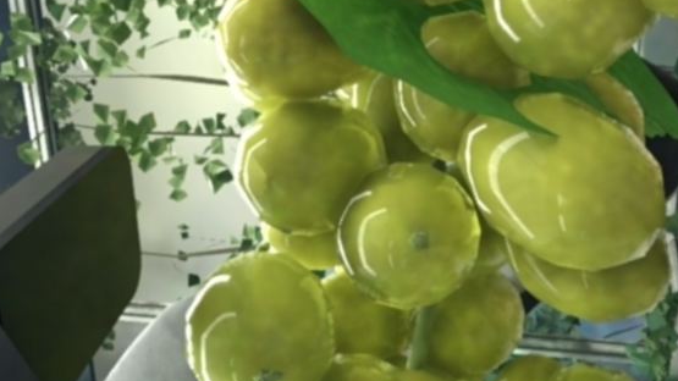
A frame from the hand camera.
Tell me the distance between the camera and point (75, 205). Give it in inches. Just the number.
Answer: 3.7
Tell me the distance from the viewpoint to point (497, 330). Give it in inches. Just the number.
Answer: 5.1
Along the viewing direction, how far away is point (249, 45), in inches? Just the number.
Answer: 3.9
Camera-to-point (287, 188) range, in inches? Just the number.
Answer: 3.9
i need the depth for point (528, 235)
Give it in inches. Just the number.
Answer: 3.5
From where this photo was taken, how far away is point (293, 143), in inches? Just the number.
Answer: 3.9
Depth reading at point (115, 310), in inches? Just the number.
Answer: 4.3
